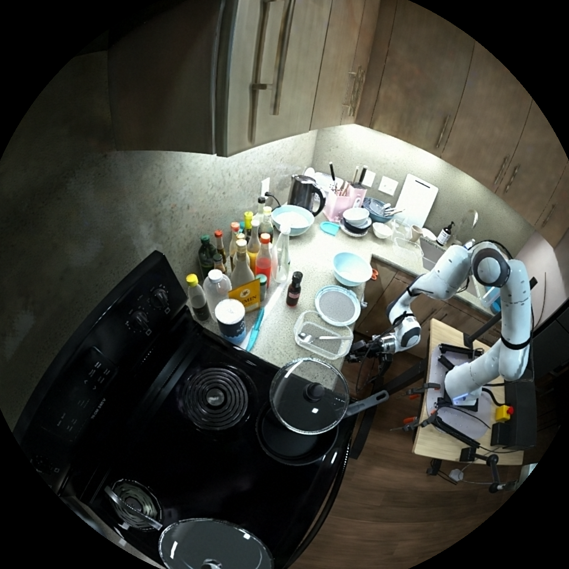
The light blue bowl at (352,275) or the clear plastic container at (305,322), which one's closer?
the clear plastic container
How far away does the cabinet door at (263,44) sit from the point where this was shot? Roughly is fine.
14 centimeters
Please tell me the depth of the point at (204,74) as seen from the camera. Roughly is fine.
14 centimeters
